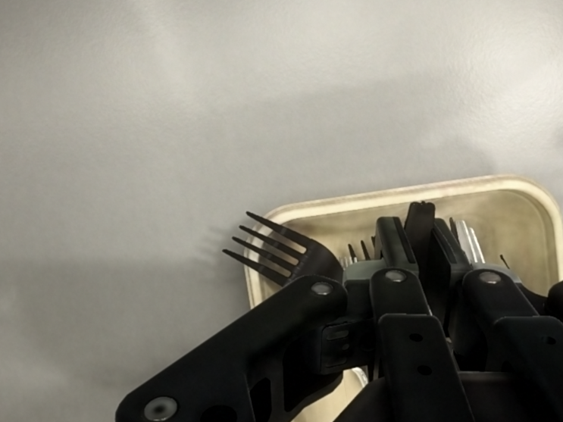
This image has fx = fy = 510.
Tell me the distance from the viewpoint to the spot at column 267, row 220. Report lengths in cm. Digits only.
23.6
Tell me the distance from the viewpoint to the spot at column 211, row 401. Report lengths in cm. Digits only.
8.6
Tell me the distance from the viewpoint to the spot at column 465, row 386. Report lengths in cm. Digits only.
9.1
